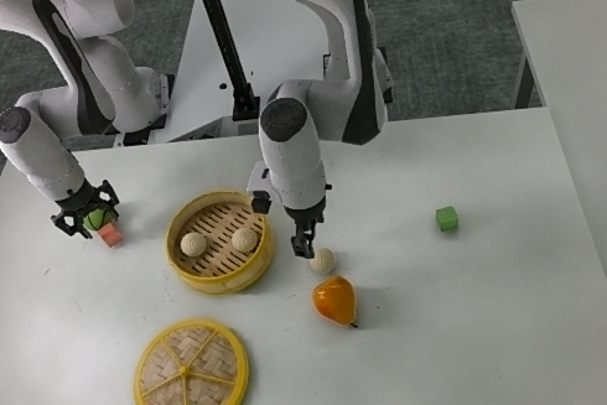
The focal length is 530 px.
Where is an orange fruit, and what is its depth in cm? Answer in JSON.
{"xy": [330, 305], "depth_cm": 96.9}
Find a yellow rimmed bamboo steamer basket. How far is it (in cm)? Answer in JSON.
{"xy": [257, 265], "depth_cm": 107.8}
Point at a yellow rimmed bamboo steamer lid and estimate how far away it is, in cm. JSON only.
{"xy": [213, 367], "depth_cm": 97.9}
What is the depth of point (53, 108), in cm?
96.8
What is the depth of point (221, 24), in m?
1.185
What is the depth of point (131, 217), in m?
1.254
